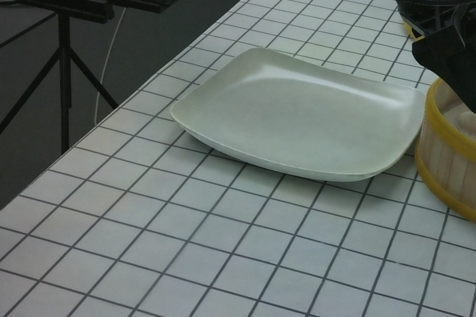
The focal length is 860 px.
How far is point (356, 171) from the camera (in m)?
0.83
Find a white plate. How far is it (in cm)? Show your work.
Position in the image: (251, 114)
Edges: (194, 88), (409, 146)
Span in pixels = √((409 − 194)² + (146 − 88)²) = 223 px
True span ≈ 23.7 cm
Depth = focal length × true span / span in pixels = 860 × 23.7 / 223 = 91.4 cm
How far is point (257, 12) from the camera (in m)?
1.20
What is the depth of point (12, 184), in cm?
210.9
